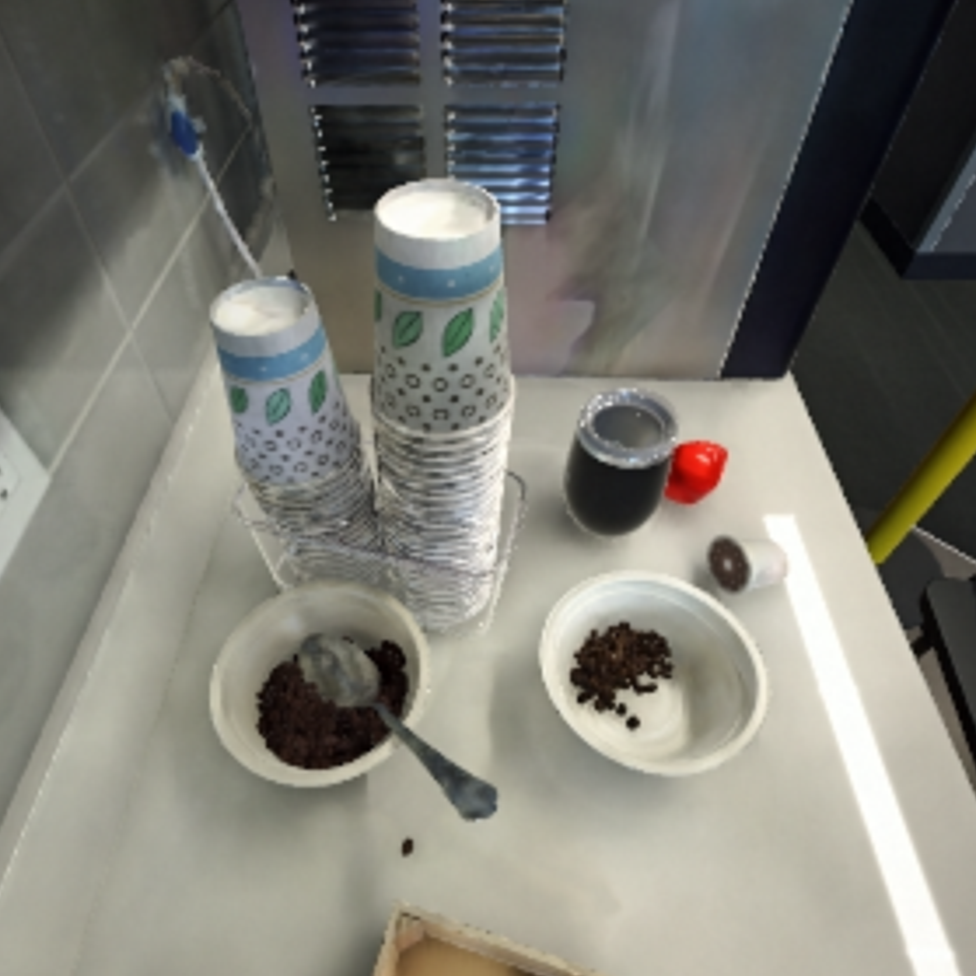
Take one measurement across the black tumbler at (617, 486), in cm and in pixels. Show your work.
Physical size ≈ 8.2 cm
Endpoints: (563, 471), (660, 499)
Size in the image = √((660 - 563)² + (499 - 471)²) = 101 px
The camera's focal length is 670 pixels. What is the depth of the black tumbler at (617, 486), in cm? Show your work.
Depth = focal length × physical size / size in the image = 670 × 8.2 / 101 = 54.4 cm
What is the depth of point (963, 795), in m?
0.462
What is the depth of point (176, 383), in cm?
56.3
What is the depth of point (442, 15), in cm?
50.6
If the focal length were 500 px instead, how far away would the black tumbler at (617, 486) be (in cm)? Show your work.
Depth = focal length × physical size / size in the image = 500 × 8.2 / 101 = 40.6 cm
